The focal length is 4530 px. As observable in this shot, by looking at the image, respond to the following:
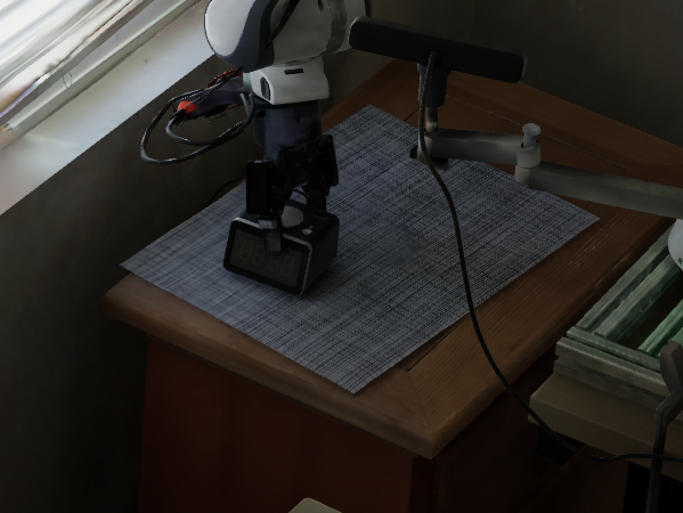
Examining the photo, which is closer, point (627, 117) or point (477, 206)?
point (477, 206)

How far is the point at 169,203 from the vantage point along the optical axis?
16.907 ft

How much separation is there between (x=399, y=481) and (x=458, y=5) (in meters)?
0.953

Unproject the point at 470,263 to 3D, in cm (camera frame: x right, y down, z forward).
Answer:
(14.2, 0.8, 500.0)

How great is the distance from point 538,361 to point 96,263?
506mm

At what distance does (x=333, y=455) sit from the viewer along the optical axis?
4889mm

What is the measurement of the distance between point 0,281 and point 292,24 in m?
0.439

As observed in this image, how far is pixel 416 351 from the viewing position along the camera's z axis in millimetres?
4868

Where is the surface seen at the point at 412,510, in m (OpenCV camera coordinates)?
(0.076, 0.273, 4.872)

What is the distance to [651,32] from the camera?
5526mm

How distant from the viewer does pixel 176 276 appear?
4941 mm

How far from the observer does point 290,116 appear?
487.7 centimetres

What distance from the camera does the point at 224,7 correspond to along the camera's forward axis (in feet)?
15.526

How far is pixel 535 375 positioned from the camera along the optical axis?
16.441 feet

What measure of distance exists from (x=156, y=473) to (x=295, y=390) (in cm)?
30.4

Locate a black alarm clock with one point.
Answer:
(291,267)
